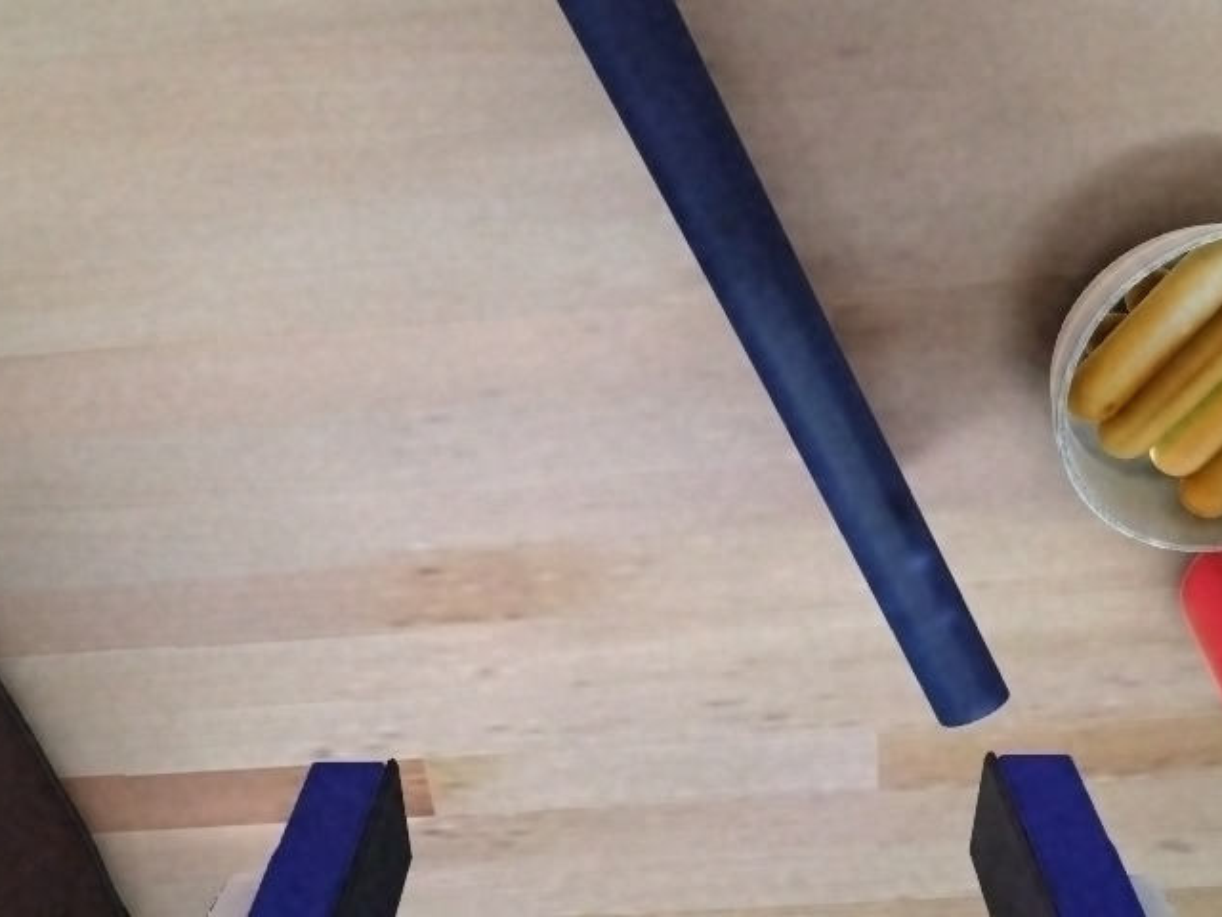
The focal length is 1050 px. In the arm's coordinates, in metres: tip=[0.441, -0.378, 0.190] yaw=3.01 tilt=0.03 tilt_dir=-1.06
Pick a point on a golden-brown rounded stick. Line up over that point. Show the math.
Golden-brown rounded stick: at (1129, 425)
Where the gripper would land: (695, 300)
Error right in the image ≈ 0.145 m
Error up in the image ≈ -0.029 m
Image right, in the arm's axes = (cos(yaw), sin(yaw)) = (cos(3.01), sin(3.01)) = (-0.991, 0.131)
Image up, in the arm's axes = (-sin(yaw), cos(yaw)) = (-0.131, -0.991)
Move = error right * image right + error up * image up = 0.145 * (-0.991, 0.131) + (-0.029) * (-0.131, -0.991) = (-0.140, 0.048) m
Target = tip + move = (0.441, -0.378) + (-0.140, 0.048) = (0.301, -0.330) m
Distance to move = sqrt((-0.140)^2 + 0.048^2) = 0.148 m
Already lined up (within 0.02 m)? 0.148 >= 0.02, so no
